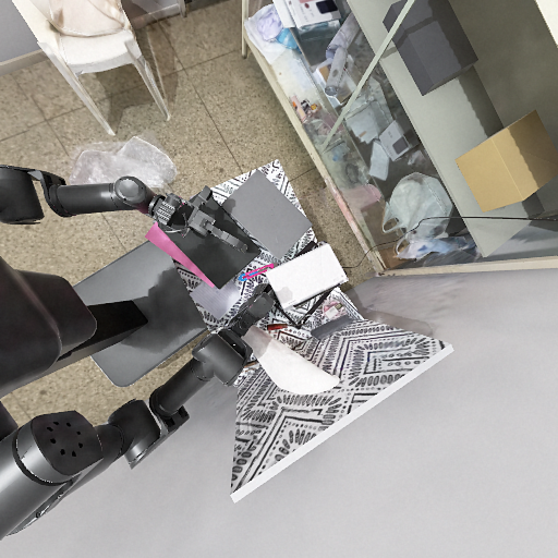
Which has the larger distance to the camera, point (x=209, y=553) or the grey closed laptop at (x=283, y=225)?
The grey closed laptop at (x=283, y=225).
Find the distance between the white rectangular slab at (x=294, y=284) and the camera. I need it in inches.
Around 33 inches.
Does the grey pouch at (x=320, y=332) sit beyond the 20 inches mark from the camera?
Yes.
please estimate depth for the pink sheet at (x=156, y=238)
I need it in inches.
Around 29 inches.
Please report the distance between the lens and point (x=39, y=303). I need it in inches.
Around 14 inches.
what is distance of point (x=146, y=257) to the camera
I need it in inches.
Around 41 inches.
Estimate depth: point (x=353, y=477). I need it in inches.
Around 15 inches.
